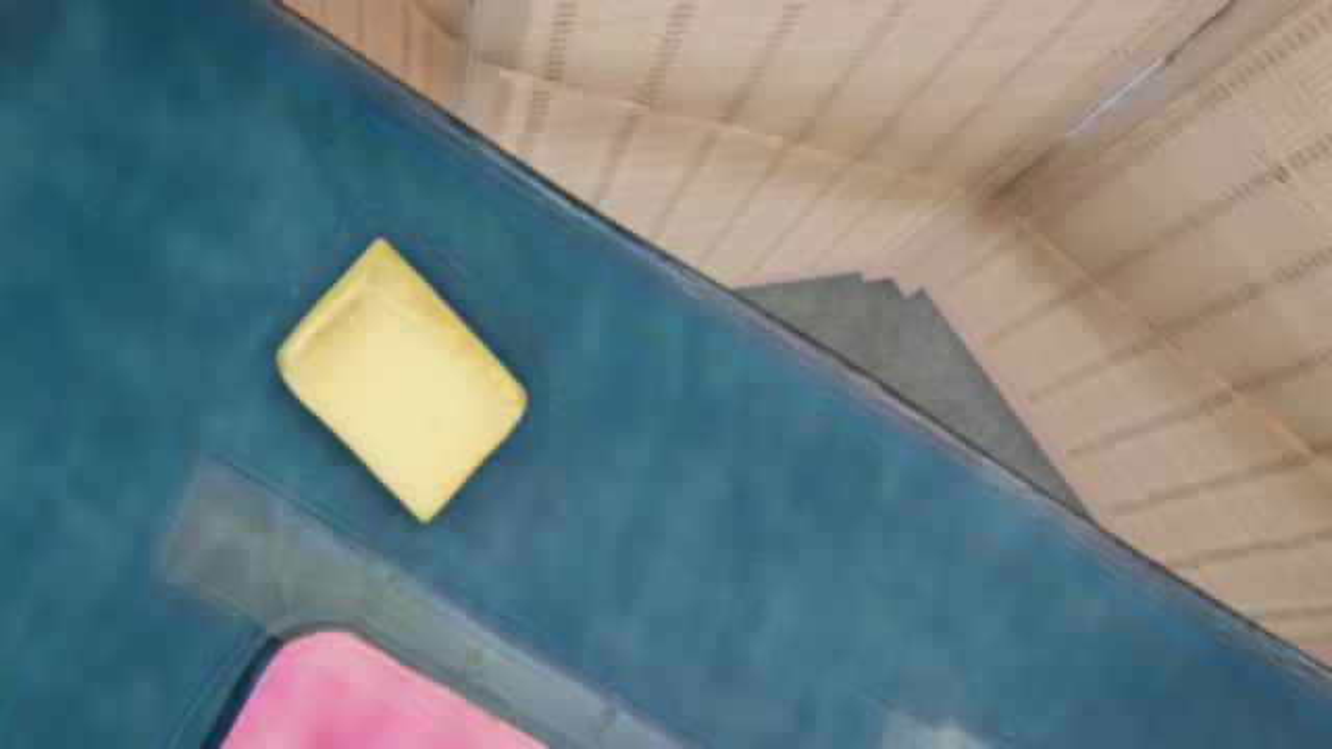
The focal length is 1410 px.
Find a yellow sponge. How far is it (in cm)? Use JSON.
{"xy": [373, 348], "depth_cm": 64.2}
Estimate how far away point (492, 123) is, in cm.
89.8
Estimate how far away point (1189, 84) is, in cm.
99.2
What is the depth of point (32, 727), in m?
0.61
